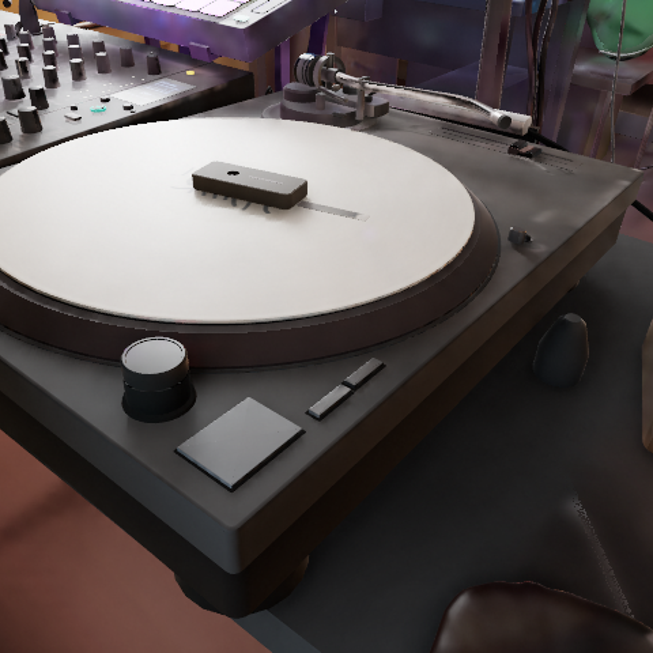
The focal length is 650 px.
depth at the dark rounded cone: 42 centimeters
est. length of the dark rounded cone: 5 centimeters
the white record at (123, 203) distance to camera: 39 centimeters
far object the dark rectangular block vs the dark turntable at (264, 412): the dark rectangular block
